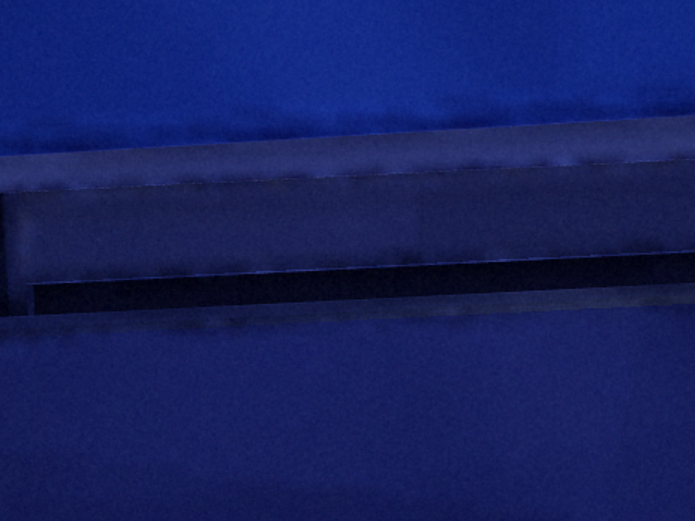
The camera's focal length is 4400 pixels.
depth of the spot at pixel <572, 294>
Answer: 665 mm.
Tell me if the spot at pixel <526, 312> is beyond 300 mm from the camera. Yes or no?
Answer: Yes.
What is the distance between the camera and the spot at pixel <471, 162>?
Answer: 677 mm.
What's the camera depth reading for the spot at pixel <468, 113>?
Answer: 635 mm.
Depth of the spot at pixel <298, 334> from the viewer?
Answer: 659 mm.
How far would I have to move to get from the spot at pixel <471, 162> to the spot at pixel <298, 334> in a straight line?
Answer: 41 mm.
